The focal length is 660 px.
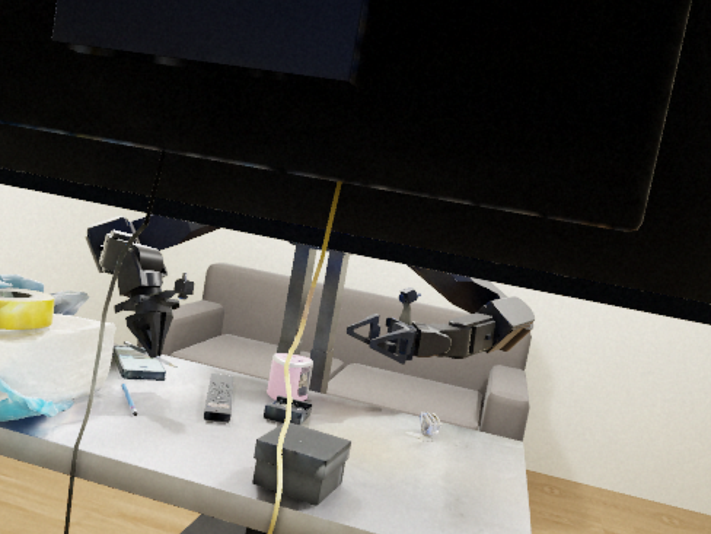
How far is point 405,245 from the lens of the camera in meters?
0.86

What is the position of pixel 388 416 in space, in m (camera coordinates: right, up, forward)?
(0.063, -0.287, 1.271)

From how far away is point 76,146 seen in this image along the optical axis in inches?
38.06

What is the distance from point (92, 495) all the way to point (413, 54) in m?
2.42

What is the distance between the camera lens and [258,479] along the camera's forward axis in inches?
34.41

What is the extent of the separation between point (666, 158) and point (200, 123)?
57.5 cm

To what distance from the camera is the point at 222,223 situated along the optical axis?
0.92 meters

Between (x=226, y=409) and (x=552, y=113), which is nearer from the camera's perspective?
(x=552, y=113)

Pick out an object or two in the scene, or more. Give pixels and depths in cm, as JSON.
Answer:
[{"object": "black tv remote", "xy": [223, 388], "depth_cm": 120.8}, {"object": "dark grey box", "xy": [300, 486], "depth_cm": 85.3}, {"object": "blue plastic bag", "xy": [28, 406], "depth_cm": 89.6}]

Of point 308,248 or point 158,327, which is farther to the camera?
point 308,248

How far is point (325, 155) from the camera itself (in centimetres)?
82.2

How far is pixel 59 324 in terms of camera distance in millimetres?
1063

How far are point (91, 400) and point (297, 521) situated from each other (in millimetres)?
320

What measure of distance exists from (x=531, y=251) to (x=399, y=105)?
24.0 cm

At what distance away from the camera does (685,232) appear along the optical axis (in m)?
0.78

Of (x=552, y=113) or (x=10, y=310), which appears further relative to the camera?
(x=10, y=310)

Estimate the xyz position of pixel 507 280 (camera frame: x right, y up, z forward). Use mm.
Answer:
(190, -17, 828)

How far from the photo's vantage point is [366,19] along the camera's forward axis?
0.77 m
